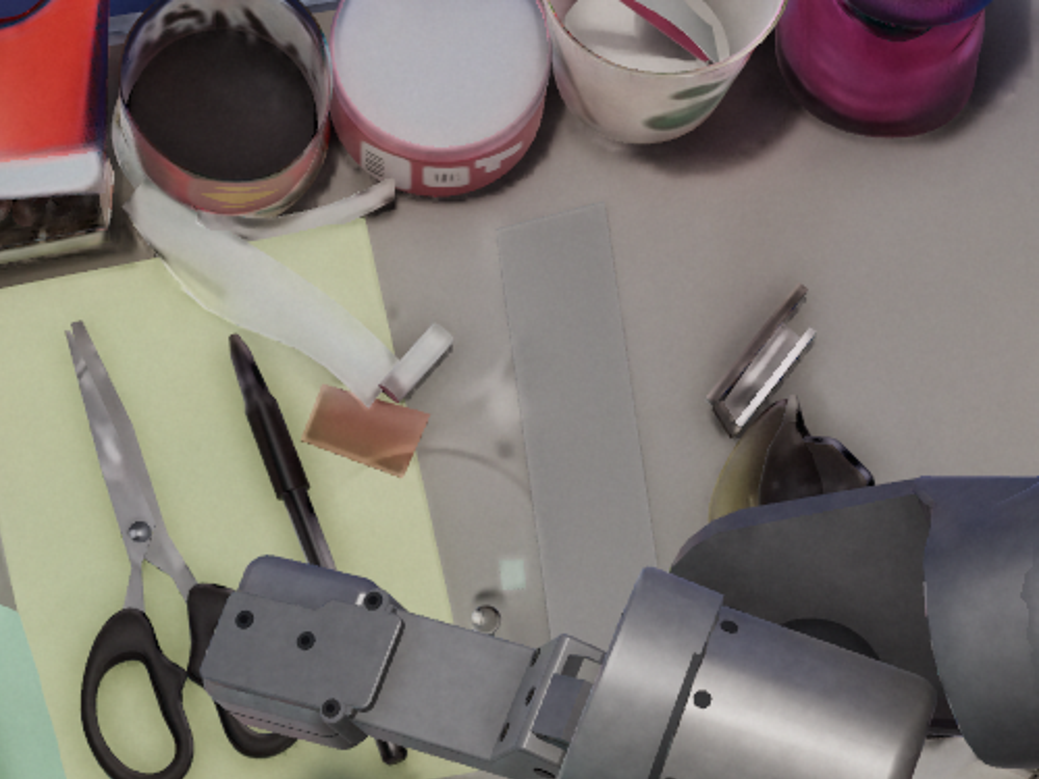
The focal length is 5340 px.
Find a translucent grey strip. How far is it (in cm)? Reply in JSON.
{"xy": [607, 518], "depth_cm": 158.2}
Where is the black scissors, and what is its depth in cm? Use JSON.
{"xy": [119, 478], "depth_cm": 157.8}
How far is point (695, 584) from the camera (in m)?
1.265
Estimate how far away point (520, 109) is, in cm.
157.1
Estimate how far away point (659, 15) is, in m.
1.590
